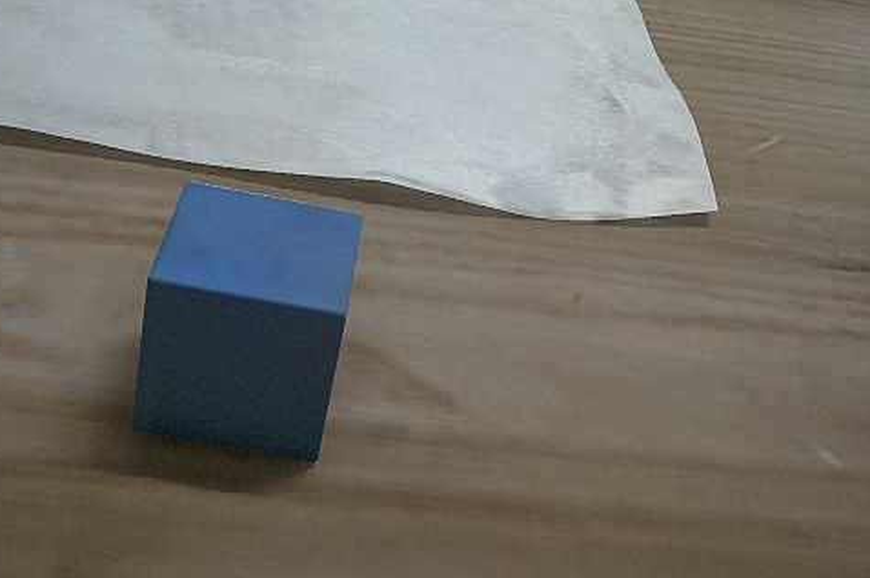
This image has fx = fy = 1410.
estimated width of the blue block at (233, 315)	2.6 cm
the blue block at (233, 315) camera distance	17.9 cm
